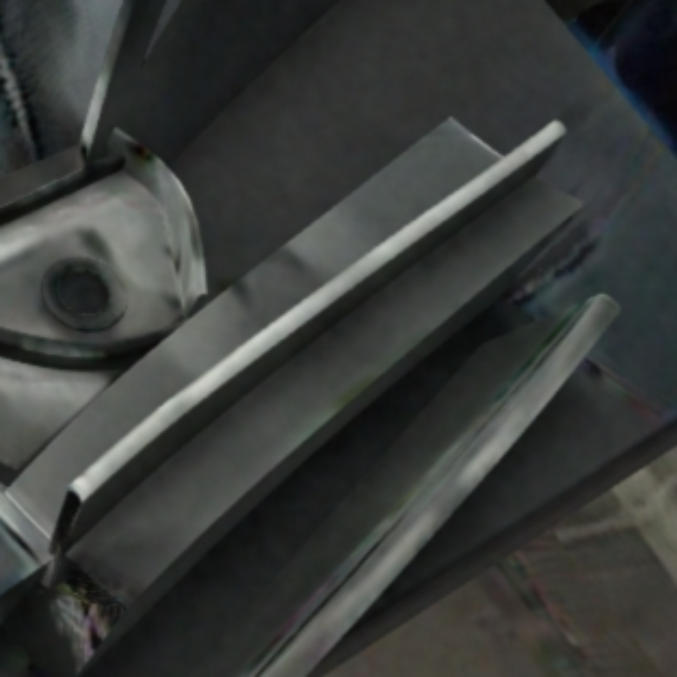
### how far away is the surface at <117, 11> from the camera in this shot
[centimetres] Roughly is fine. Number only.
41

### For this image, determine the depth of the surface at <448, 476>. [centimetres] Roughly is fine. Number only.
39

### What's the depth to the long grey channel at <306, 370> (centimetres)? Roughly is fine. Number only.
38

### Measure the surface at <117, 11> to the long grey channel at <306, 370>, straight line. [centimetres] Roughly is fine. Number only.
9

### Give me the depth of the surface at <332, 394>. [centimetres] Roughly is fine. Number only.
38

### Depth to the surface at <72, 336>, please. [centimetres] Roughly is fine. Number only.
39

